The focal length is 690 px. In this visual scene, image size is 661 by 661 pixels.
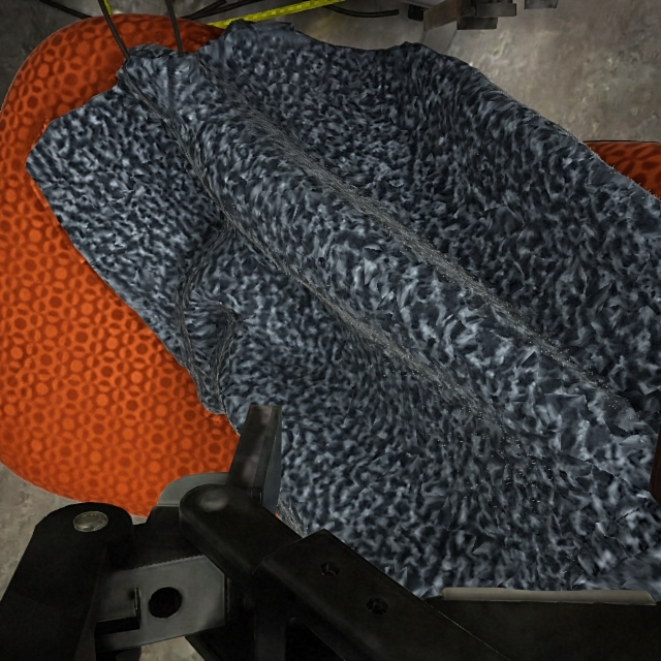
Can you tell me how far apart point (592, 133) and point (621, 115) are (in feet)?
0.20

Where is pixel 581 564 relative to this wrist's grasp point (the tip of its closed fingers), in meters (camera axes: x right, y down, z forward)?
(0.097, 0.096, 0.181)

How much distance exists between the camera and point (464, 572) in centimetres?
40.5

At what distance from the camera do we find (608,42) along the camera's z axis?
1.18 m

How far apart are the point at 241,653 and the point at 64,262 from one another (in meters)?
0.64

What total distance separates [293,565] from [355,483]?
39.8cm

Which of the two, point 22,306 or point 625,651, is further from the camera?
point 22,306

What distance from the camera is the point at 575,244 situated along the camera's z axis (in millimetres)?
409

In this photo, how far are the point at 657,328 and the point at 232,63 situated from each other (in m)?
0.41

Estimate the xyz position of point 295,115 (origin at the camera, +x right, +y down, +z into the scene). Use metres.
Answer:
(-0.030, -0.184, 0.594)

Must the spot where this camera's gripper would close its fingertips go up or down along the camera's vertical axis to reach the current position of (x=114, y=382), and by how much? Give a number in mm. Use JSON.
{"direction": "down", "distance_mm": 31}

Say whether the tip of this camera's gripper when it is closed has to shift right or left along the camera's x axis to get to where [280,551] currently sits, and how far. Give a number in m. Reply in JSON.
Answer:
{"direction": "left", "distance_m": 0.038}

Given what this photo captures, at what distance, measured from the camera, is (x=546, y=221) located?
0.43 metres

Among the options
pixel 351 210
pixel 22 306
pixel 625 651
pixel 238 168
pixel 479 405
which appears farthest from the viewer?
pixel 22 306

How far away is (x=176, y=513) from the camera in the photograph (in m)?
0.12

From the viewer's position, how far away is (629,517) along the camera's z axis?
32.6cm

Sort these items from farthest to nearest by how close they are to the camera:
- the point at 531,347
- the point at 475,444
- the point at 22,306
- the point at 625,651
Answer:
the point at 22,306, the point at 475,444, the point at 531,347, the point at 625,651

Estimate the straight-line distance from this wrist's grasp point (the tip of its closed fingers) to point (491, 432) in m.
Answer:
0.24

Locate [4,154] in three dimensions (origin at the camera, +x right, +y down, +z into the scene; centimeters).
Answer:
(-30.8, -16.7, 65.7)

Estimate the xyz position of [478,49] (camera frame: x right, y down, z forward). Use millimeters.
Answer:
(246, -467, 1152)

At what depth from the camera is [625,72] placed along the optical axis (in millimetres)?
1204

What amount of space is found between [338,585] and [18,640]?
0.129 feet

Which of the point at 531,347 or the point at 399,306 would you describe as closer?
the point at 531,347

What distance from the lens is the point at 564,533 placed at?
1.185ft

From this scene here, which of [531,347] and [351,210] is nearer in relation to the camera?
[531,347]

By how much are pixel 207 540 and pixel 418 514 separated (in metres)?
0.37

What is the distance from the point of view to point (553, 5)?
0.41 metres
